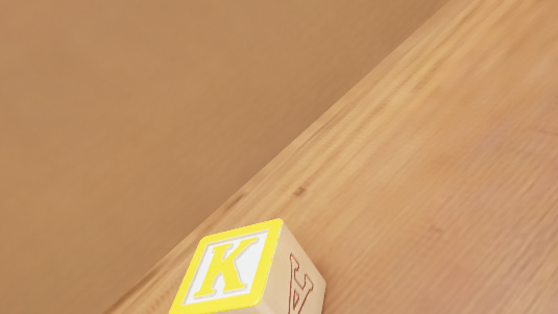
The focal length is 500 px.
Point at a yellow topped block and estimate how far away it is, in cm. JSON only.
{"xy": [233, 299], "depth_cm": 12.7}
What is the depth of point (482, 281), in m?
0.13
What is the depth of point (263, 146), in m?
0.23
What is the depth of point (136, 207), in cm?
20.7
